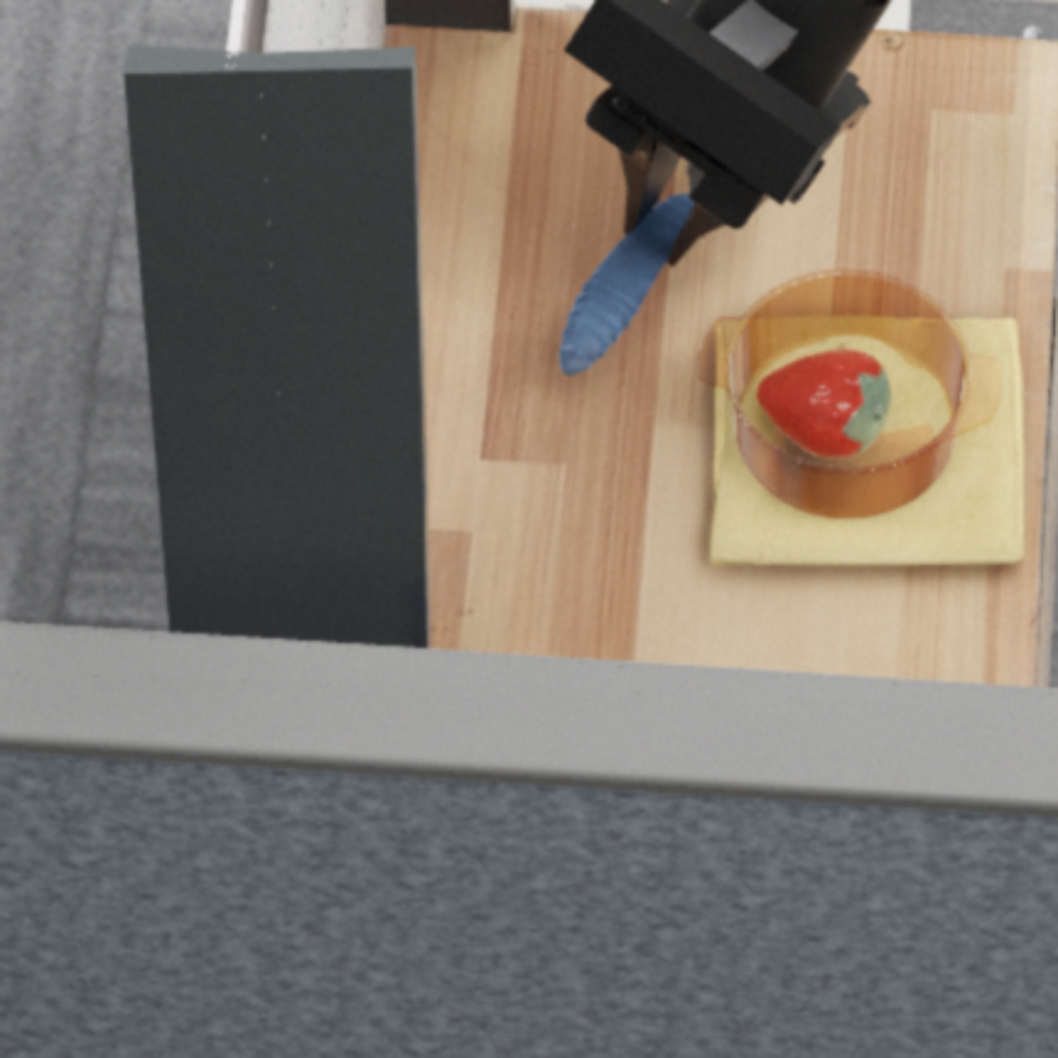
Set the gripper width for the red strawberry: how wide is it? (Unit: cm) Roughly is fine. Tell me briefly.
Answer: I'd say 4 cm.
